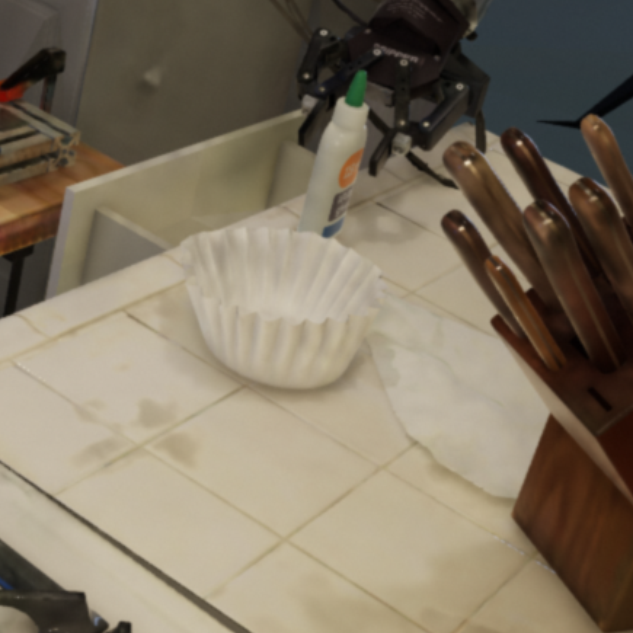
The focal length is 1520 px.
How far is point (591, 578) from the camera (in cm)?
88.5
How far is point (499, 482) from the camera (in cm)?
96.8
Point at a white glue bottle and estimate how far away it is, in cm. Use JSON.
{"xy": [325, 208], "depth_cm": 119.8}
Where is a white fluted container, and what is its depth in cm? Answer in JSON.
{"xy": [251, 303], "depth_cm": 110.5}
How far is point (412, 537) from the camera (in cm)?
91.6
